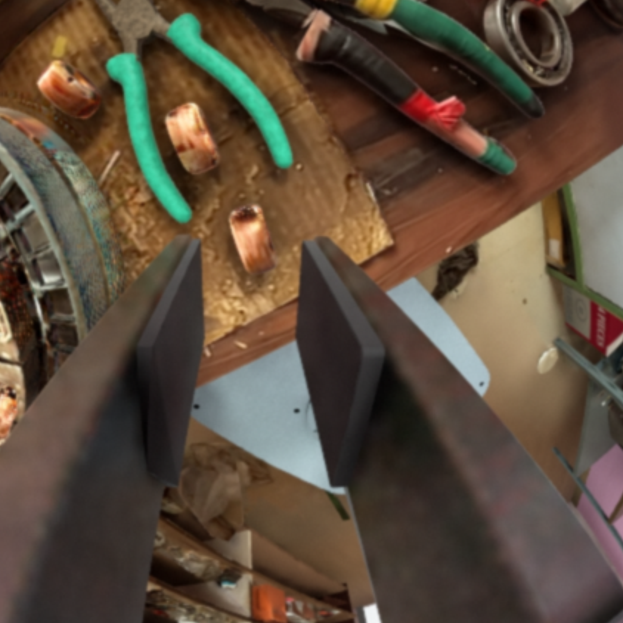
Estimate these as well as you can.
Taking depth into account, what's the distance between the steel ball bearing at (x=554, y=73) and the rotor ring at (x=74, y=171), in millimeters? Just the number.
245

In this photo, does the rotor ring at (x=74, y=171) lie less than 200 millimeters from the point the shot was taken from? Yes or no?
Yes

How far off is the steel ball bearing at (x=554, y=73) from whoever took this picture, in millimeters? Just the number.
133

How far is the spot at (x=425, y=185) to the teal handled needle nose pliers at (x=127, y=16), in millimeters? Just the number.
155

